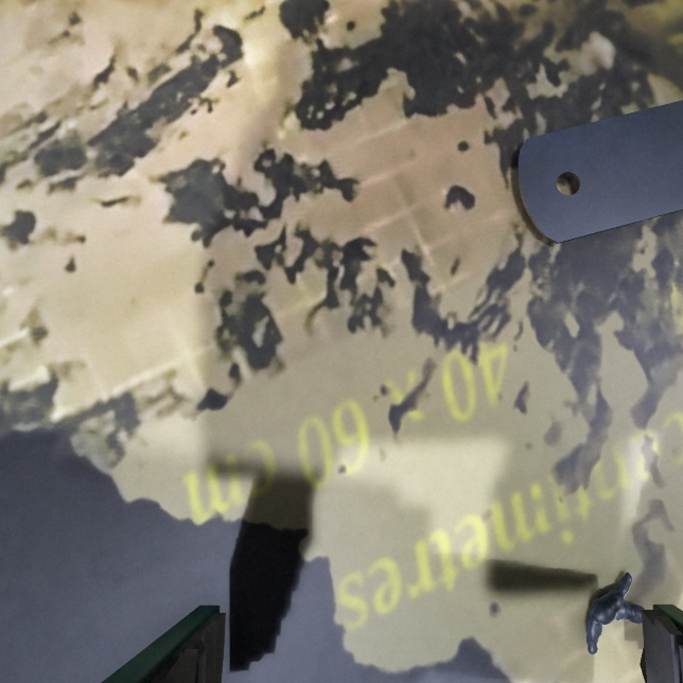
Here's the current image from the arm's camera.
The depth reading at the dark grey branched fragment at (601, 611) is 64 millimeters.
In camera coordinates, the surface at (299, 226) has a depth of 91 millimeters.
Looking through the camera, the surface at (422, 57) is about 92 millimeters away.
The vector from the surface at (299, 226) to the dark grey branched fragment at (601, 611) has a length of 110 millimeters.
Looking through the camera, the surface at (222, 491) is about 85 millimeters away.
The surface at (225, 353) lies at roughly 89 millimeters from the camera.
